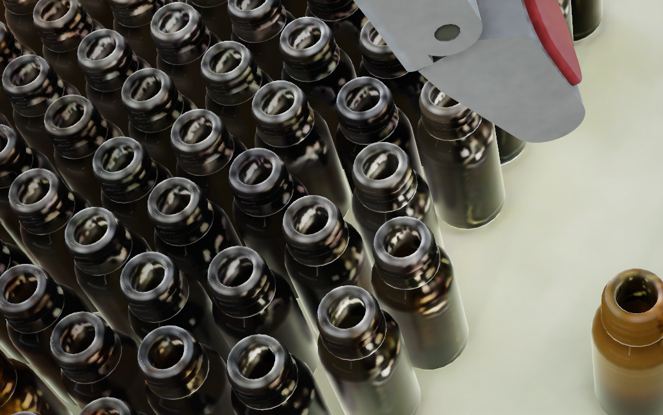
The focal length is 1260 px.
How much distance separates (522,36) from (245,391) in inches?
4.53

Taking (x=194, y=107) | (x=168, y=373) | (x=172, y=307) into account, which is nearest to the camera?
(x=168, y=373)

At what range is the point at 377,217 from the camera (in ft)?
1.184

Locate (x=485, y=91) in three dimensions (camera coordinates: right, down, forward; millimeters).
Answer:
(37, -28, 304)

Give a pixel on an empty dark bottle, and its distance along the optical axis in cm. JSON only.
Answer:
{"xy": [433, 292], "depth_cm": 34.5}

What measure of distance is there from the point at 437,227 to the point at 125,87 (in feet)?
0.344

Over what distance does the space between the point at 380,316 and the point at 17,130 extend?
17.1 centimetres

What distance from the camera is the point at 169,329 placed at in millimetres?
337

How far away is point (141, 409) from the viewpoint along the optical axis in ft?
1.188

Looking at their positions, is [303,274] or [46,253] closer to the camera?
[303,274]

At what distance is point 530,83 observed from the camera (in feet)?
0.997

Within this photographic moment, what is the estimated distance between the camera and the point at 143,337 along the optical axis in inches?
14.12

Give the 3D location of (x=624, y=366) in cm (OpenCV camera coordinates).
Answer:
(7.6, 4.1, 32.5)

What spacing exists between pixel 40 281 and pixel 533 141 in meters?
0.142

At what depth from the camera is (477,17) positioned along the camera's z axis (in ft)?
0.915

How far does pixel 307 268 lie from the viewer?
35.6 centimetres

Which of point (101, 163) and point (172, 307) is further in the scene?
point (101, 163)

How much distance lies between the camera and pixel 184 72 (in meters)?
0.407
